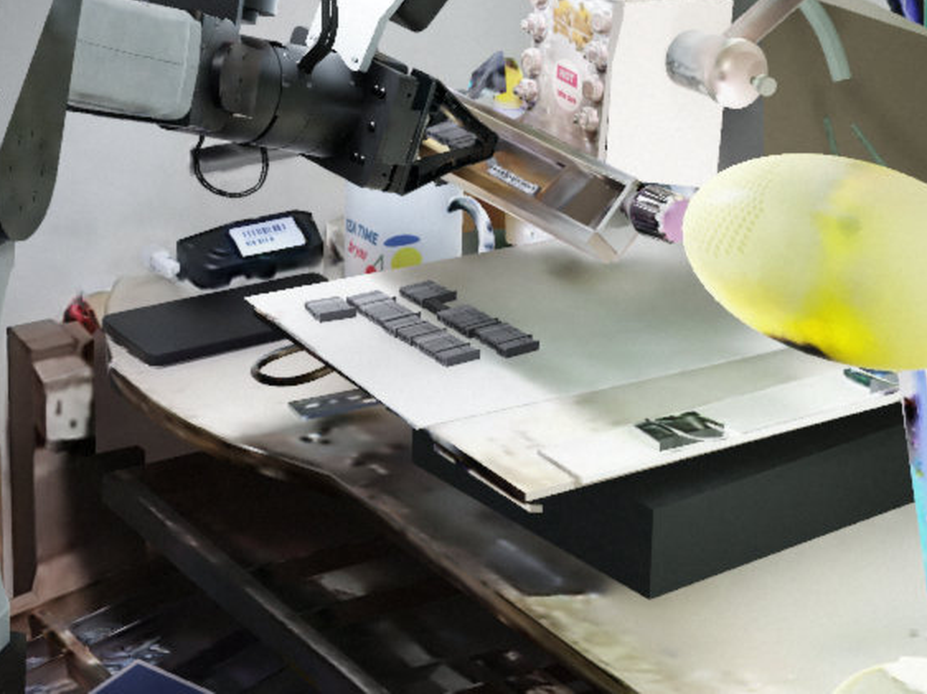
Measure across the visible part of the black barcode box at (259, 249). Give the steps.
True size ~ 12.1 cm
Edges: (152, 268), (321, 239)
Size in the image = sqrt((321 - 152)**2 + (268 - 239)**2) = 171 px
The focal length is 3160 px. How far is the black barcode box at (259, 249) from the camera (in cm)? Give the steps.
Distance = focal length * true size / size in the image = 3160 * 12.1 / 171 = 223.6 cm
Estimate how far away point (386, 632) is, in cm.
198.7
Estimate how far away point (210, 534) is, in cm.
211.1
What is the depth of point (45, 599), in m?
2.190
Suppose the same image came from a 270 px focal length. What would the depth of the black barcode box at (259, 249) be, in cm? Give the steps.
Distance = focal length * true size / size in the image = 270 * 12.1 / 171 = 19.1 cm
